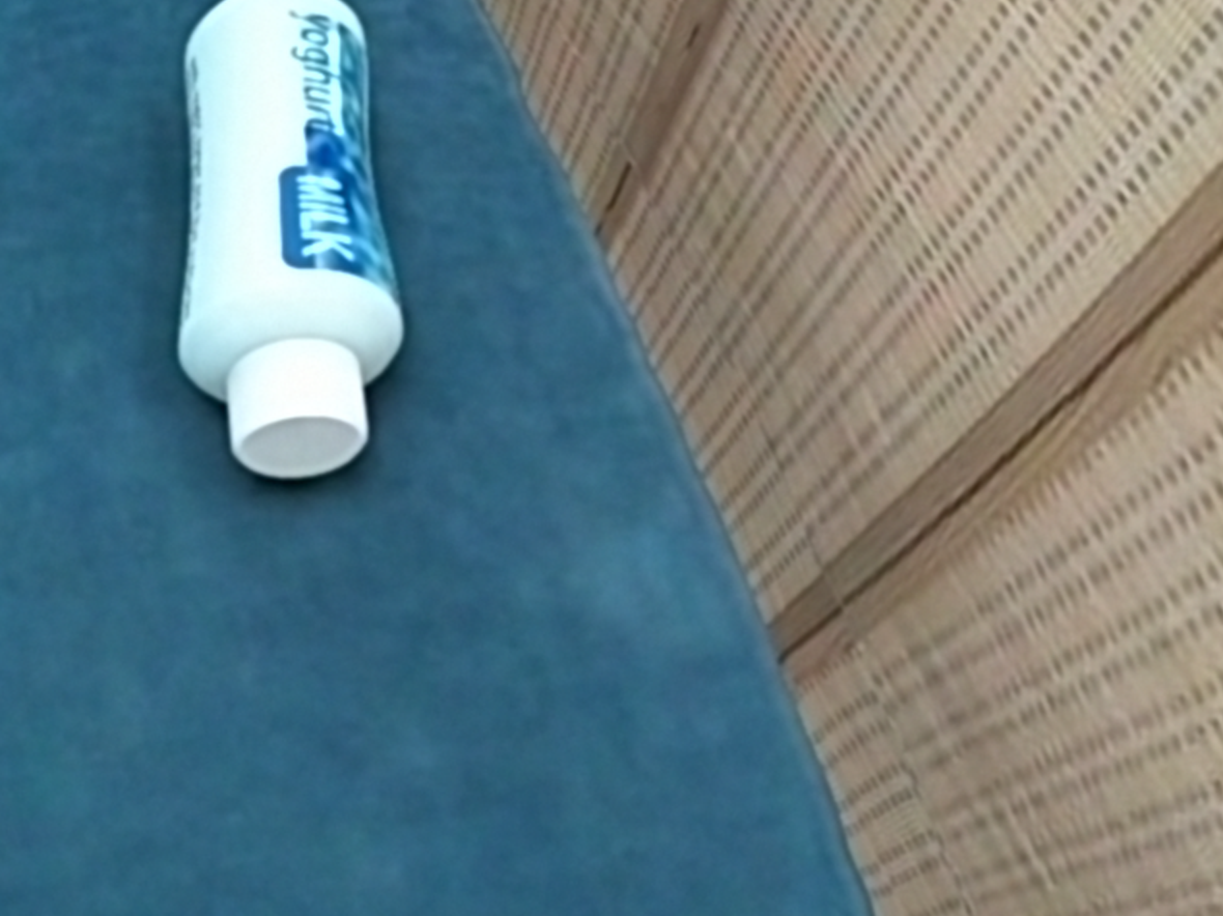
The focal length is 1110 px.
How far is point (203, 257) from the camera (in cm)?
31.3
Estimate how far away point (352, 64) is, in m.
0.360
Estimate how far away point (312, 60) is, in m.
0.347
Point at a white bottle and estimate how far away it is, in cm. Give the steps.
Pixel: (286, 93)
Endpoints: (191, 199), (370, 179)
Apparent size = √((370 - 191)² + (199 - 179)²) = 180 px
True size ≈ 5.7 cm
Distance from the camera = focal length × true size / apparent size = 1110 × 5.7 / 180 = 35.1 cm
